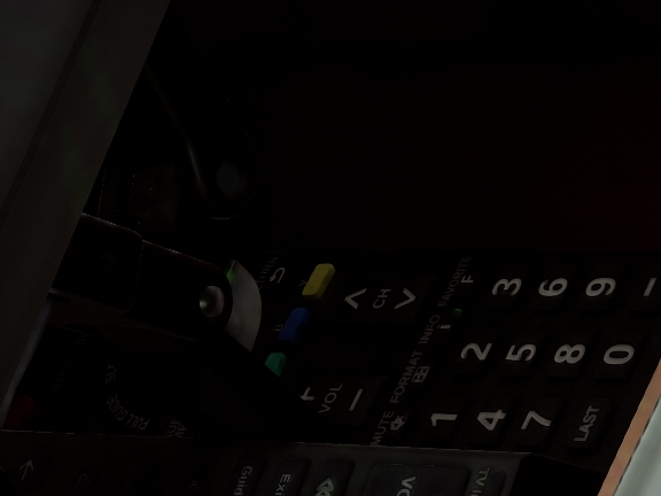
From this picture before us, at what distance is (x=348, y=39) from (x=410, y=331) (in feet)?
0.390

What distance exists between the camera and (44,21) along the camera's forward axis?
1.048 ft

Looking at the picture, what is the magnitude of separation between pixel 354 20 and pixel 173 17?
0.203 meters

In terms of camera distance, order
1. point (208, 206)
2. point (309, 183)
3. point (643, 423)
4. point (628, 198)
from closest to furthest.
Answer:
point (643, 423) → point (208, 206) → point (628, 198) → point (309, 183)

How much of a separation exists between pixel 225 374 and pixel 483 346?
85 mm

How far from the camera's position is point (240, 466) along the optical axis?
0.497m

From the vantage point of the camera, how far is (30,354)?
0.449m

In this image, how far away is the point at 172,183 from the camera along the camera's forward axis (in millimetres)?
476

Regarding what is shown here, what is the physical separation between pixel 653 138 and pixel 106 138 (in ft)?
0.949

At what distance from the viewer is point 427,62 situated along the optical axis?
66.1 centimetres

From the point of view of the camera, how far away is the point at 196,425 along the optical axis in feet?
1.654

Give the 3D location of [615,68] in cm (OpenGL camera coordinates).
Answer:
(5.7, 3.6, -62.7)

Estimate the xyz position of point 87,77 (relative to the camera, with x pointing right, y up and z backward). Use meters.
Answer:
(-0.025, 0.017, -0.322)

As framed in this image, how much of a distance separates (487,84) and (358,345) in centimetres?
9.0

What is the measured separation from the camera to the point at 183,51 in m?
0.467

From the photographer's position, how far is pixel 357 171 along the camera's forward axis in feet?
2.134

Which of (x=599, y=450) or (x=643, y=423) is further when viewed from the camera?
(x=599, y=450)

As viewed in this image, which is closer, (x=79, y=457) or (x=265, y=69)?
(x=79, y=457)

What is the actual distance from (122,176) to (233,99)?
20.8cm

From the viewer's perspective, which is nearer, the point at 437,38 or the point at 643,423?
the point at 643,423

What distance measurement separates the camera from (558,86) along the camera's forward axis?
63.3cm

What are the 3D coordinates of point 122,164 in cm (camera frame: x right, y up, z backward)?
(-3.2, 1.3, -48.4)

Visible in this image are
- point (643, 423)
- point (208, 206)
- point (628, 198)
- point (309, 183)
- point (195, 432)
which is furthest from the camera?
point (309, 183)
